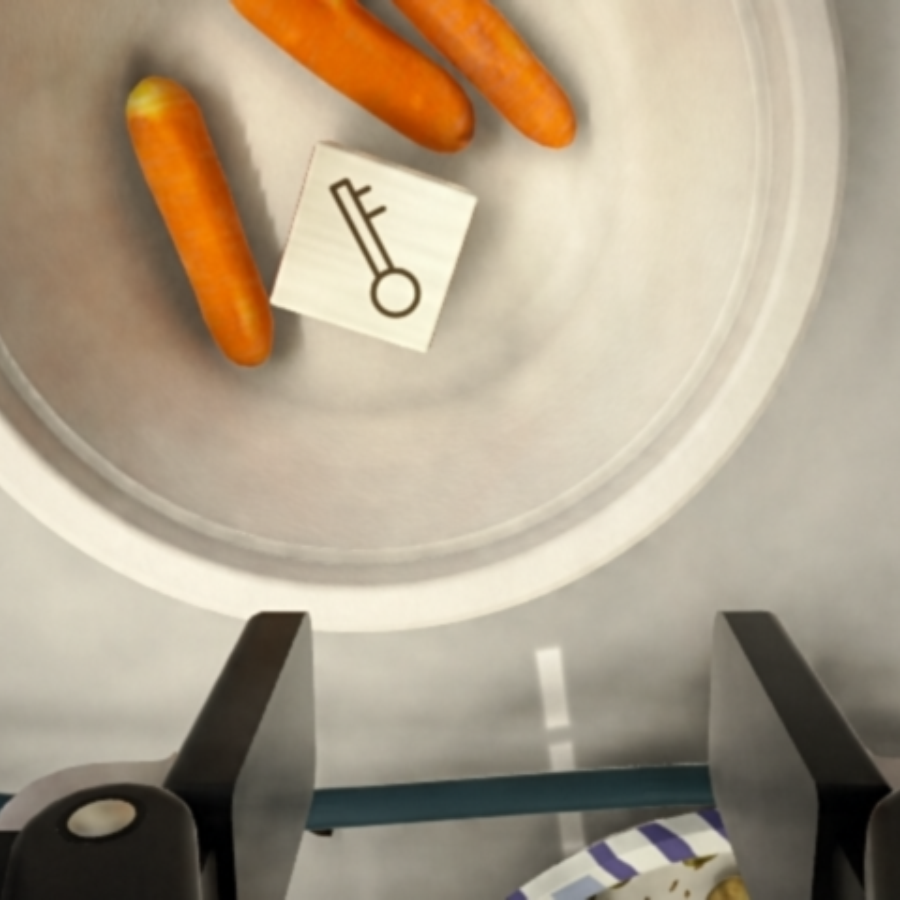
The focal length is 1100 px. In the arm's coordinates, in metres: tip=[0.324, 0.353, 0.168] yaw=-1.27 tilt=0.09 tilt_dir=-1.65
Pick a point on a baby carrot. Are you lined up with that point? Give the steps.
Baby carrot: at (445, 122)
Going straight down, the gripper lands at: (461, 439)
Offset right in the picture ~ -0.003 m
Offset up in the picture ~ 0.061 m
Picture right, in the arm's axes = (cos(yaw), sin(yaw)) = (cos(-1.27), sin(-1.27)) = (0.296, -0.955)
Picture up, in the arm's axes = (-sin(yaw), cos(yaw)) = (0.955, 0.296)
Move = offset right * picture right + offset up * picture up = -0.003 * (0.296, -0.955) + 0.061 * (0.955, 0.296) = (0.057, 0.021) m
Target = tip + move = (0.324, 0.353) + (0.057, 0.021) = (0.381, 0.374) m
Distance to move = sqrt(0.057**2 + 0.021**2) = 0.061 m
Lined up (within 0.02 m)? 0.061 >= 0.02, so no
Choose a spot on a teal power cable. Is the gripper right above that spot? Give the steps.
Teal power cable: at (662, 780)
Going straight down, the gripper lands at: (461, 439)
Offset right in the picture ~ 0.040 m
Offset up in the picture ~ -0.072 m
Picture right, in the arm's axes = (cos(yaw), sin(yaw)) = (cos(-1.27), sin(-1.27)) = (0.296, -0.955)
Picture up, in the arm's axes = (-sin(yaw), cos(yaw)) = (0.955, 0.296)
Move = offset right * picture right + offset up * picture up = 0.040 * (0.296, -0.955) + (-0.072) * (0.955, 0.296) = (-0.057, -0.060) m
Target = tip + move = (0.324, 0.353) + (-0.057, -0.060) = (0.267, 0.293) m
Distance to move = sqrt((-0.057)**2 + (-0.060)**2) = 0.083 m
Lined up (within 0.02 m)? 0.083 >= 0.02, so no
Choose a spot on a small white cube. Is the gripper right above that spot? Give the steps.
Small white cube: at (381, 220)
Going straight down, the gripper lands at: (461, 439)
Offset right in the picture ~ -0.015 m
Offset up in the picture ~ 0.045 m
Picture right, in the arm's axes = (cos(yaw), sin(yaw)) = (cos(-1.27), sin(-1.27)) = (0.296, -0.955)
Picture up, in the arm's axes = (-sin(yaw), cos(yaw)) = (0.955, 0.296)
Move = offset right * picture right + offset up * picture up = -0.015 * (0.296, -0.955) + 0.045 * (0.955, 0.296) = (0.039, 0.028) m
Target = tip + move = (0.324, 0.353) + (0.039, 0.028) = (0.363, 0.381) m
Distance to move = sqrt(0.039**2 + 0.028**2) = 0.048 m
Lined up (within 0.02 m)? 0.048 >= 0.02, so no
